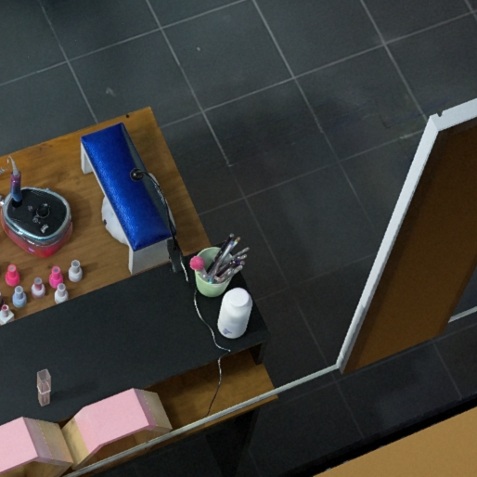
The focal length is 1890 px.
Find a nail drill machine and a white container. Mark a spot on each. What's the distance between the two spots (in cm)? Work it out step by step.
Nail drill machine: pixel (43, 220), depth ≈ 446.0 cm
White container: pixel (238, 319), depth ≈ 417.2 cm
Offset across the image ≈ 50.2 cm
Depth offset = 446.0 - 417.2 = 28.8 cm
Distance = √(offset across the image² + depth offset²) = √(50.2² + 28.8²) = 57.9 cm
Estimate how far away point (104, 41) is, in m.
5.752
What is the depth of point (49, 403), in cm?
418.1
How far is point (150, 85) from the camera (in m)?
5.695
